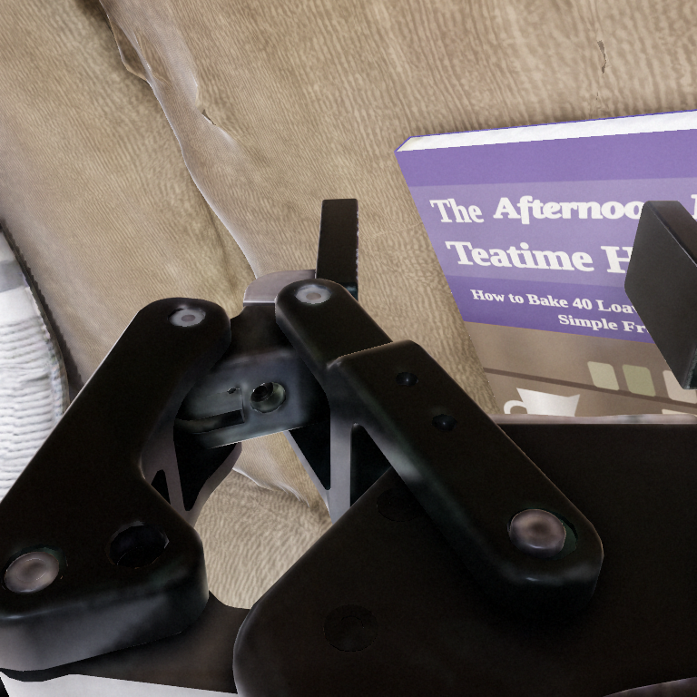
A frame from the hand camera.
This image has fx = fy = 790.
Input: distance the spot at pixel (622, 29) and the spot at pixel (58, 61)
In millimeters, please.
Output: 313
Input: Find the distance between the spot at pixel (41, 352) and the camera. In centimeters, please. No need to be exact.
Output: 65
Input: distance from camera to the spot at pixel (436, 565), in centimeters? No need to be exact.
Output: 8
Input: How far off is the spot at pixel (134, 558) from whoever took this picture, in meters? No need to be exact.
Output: 0.08
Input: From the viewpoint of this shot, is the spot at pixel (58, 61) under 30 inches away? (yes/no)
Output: Yes
